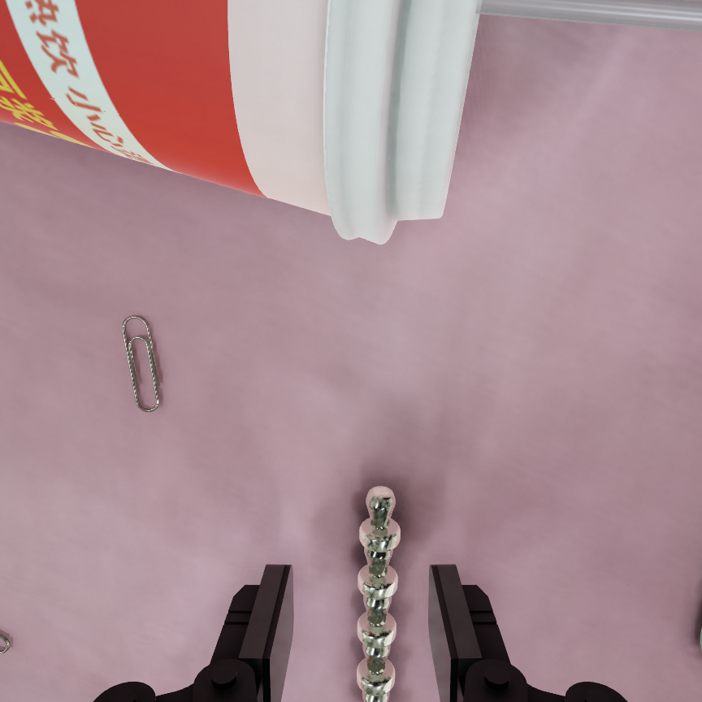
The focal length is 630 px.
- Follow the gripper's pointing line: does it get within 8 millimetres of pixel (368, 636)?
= no
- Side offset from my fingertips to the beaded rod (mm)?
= right: 6
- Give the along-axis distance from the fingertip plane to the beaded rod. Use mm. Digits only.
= 12
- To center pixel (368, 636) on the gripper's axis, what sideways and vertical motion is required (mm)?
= right: 2, then down: 19
